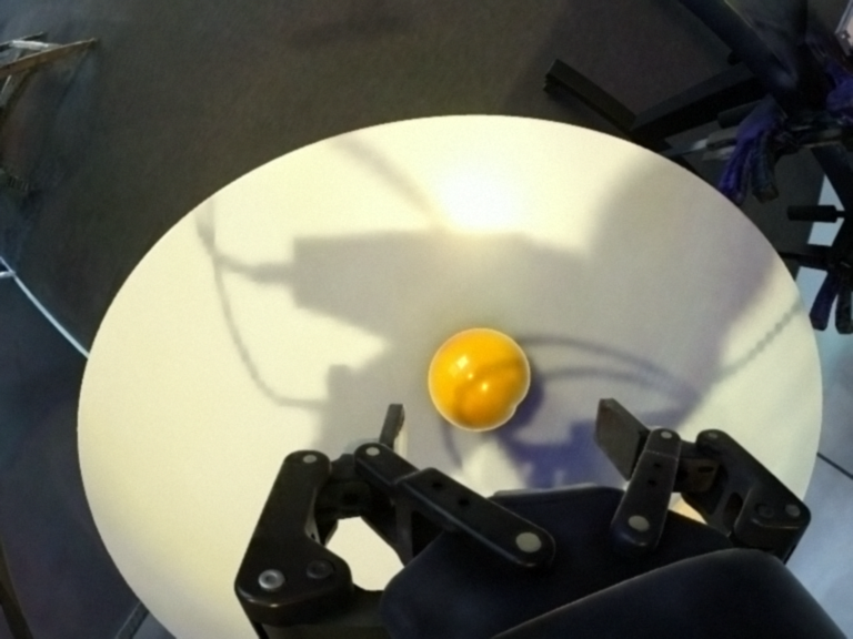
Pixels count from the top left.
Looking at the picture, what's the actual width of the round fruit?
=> about 55 millimeters
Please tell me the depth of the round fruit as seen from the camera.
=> about 191 millimeters
